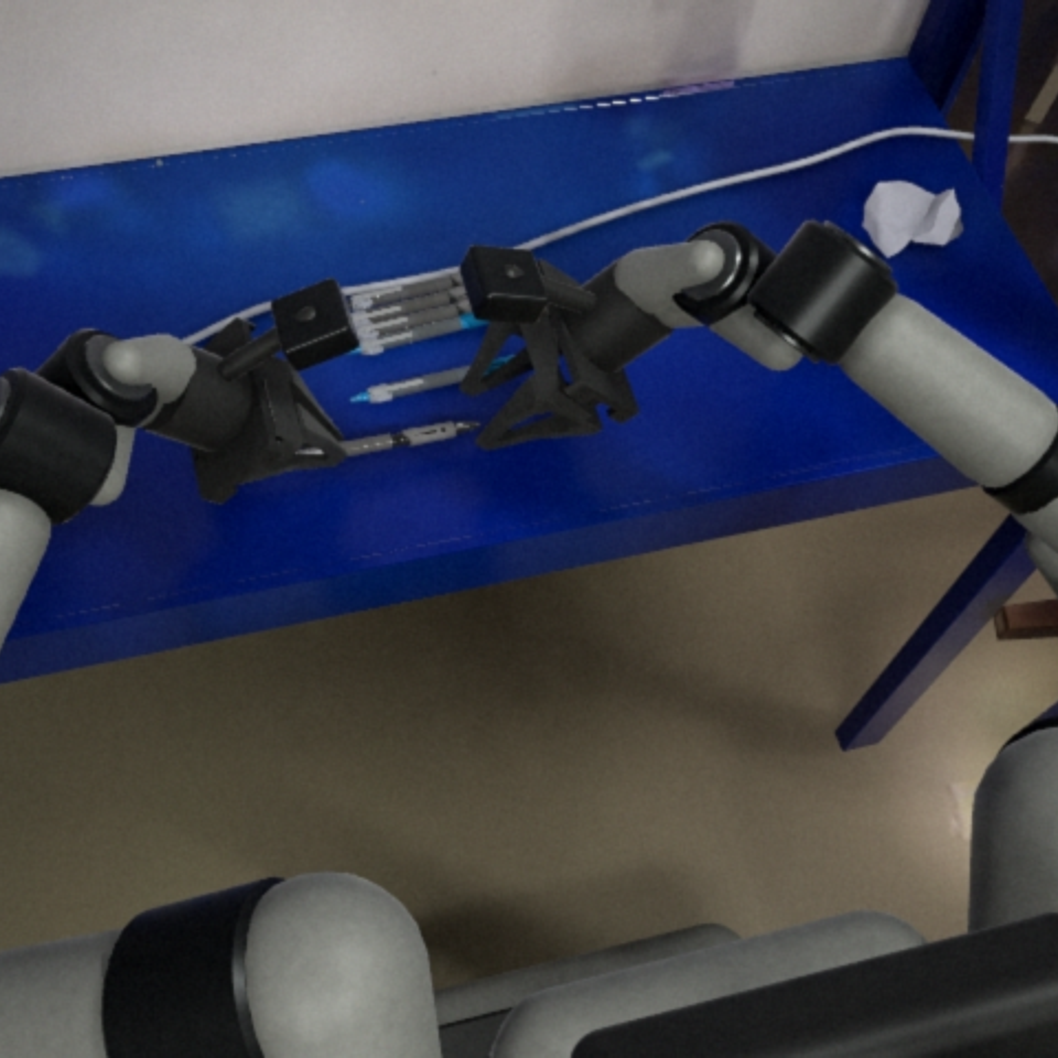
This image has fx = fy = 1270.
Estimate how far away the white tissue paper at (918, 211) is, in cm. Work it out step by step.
True size ~ 7.7 cm
Edges: (862, 225), (957, 202)
Apparent size = sqrt((957 - 862)**2 + (225 - 202)**2) = 98 px
Depth = focal length * true size / apparent size = 1270 * 7.7 / 98 = 99.8 cm
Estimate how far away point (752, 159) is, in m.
1.053
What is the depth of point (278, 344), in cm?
73.6
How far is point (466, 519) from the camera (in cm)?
86.3
